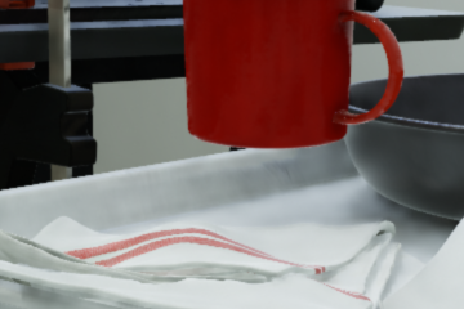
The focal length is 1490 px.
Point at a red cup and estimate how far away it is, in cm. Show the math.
Location: (285, 53)
Opposite edges: (185, 60), (398, 41)
Apparent size = sqrt((398 - 185)^2 + (60 - 41)^2) = 214 px
True size: about 10.1 cm
Distance = focal length * true size / apparent size = 1490 * 10.1 / 214 = 70.3 cm
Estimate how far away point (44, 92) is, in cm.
91.6
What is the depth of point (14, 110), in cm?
94.4
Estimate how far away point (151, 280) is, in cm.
51.3
